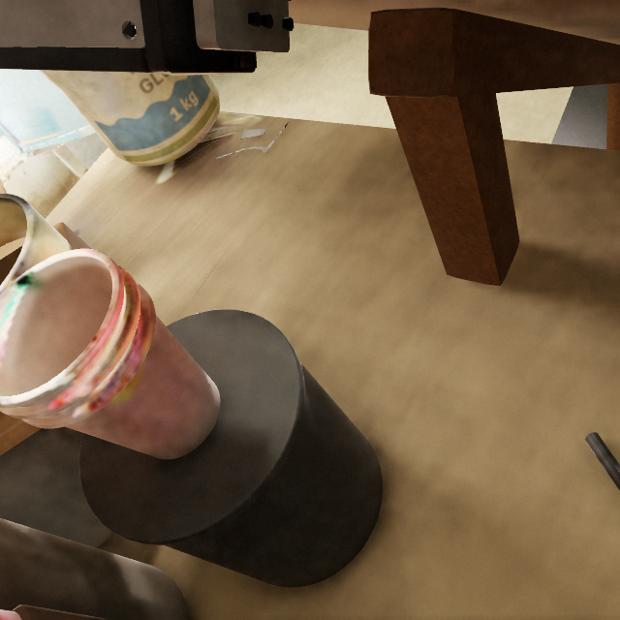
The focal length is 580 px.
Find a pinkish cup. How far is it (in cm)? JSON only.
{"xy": [97, 359], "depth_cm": 14.6}
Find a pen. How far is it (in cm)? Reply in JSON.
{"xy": [604, 453], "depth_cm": 24.9}
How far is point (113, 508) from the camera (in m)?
0.19
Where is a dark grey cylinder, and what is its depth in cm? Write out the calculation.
Pixel: (301, 496)
Endpoints: (177, 550), (312, 375)
Apparent span = √((312 - 177)² + (550 - 375)²) = 221 px
Actual span ≈ 7.3 cm
Distance = focal length × actual span / apparent span = 580 × 7.3 / 221 = 19.2 cm
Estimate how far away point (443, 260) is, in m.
0.32
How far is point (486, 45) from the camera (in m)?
0.23
